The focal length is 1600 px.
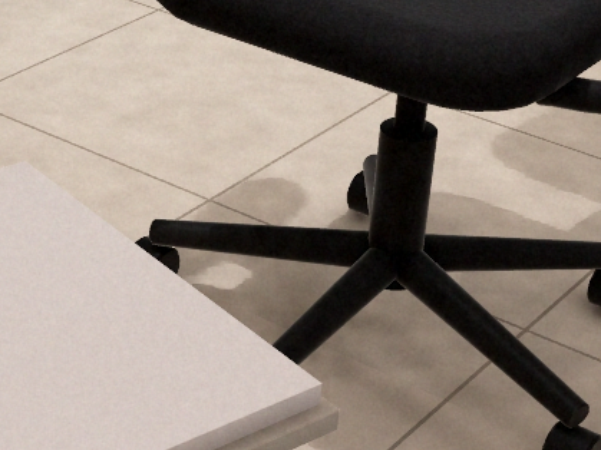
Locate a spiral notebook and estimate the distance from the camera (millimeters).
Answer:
(15,413), 421 millimeters

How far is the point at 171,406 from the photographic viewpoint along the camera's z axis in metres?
0.430

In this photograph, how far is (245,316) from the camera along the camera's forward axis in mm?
1829

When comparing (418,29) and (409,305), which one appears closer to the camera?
(418,29)

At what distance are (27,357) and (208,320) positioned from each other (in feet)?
0.181

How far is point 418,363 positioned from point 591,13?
49.5 cm

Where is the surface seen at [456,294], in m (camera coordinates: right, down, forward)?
(0.161, 0.072, 1.685)

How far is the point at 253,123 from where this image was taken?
7.403ft

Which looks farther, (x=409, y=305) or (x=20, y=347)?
(x=409, y=305)

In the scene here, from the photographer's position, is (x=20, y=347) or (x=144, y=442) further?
(x=20, y=347)

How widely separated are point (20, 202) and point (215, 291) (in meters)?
1.353

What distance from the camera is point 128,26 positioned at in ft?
8.299

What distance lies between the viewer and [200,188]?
208.2 cm

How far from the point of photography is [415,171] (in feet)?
5.501

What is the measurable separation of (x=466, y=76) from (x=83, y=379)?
3.125 ft

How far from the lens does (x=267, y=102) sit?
2.320m

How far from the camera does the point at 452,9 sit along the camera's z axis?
140.7 cm

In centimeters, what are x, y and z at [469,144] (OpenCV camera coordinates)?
(23.3, -11.2, 224.7)
